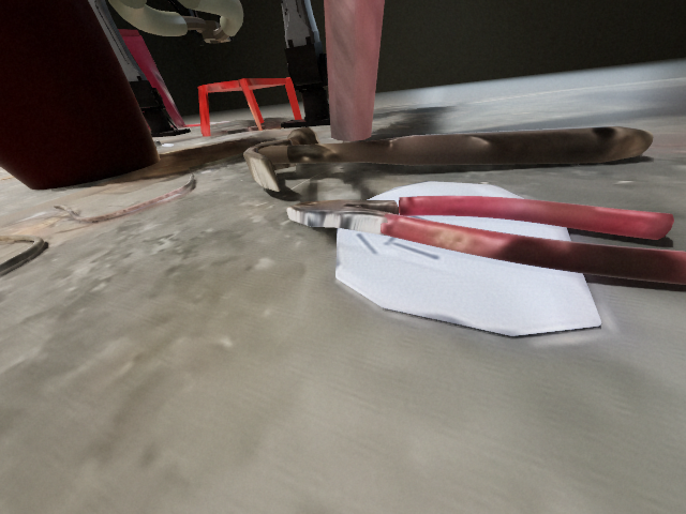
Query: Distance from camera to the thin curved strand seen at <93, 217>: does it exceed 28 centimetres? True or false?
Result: false
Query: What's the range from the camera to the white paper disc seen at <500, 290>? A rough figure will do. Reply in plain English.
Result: Looks like 8 centimetres.
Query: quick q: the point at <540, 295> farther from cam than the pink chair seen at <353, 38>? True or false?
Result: false
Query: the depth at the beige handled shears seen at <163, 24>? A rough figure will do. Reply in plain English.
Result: Estimated at 11 centimetres.
